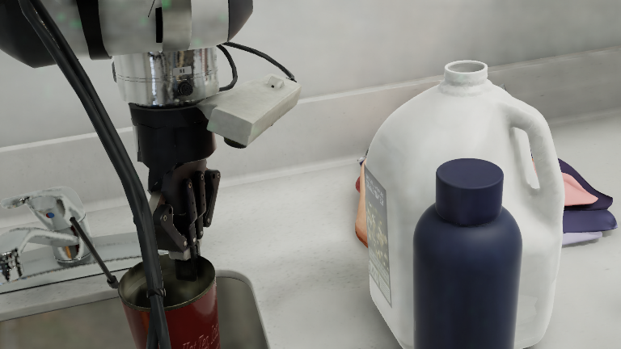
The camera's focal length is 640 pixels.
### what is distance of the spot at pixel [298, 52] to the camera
roughly 860 mm

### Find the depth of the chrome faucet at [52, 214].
roughly 678 mm

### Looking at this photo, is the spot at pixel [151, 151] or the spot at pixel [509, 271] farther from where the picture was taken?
the spot at pixel [151, 151]

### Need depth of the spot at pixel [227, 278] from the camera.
roughly 739 mm

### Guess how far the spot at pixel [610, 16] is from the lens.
roughly 952 mm

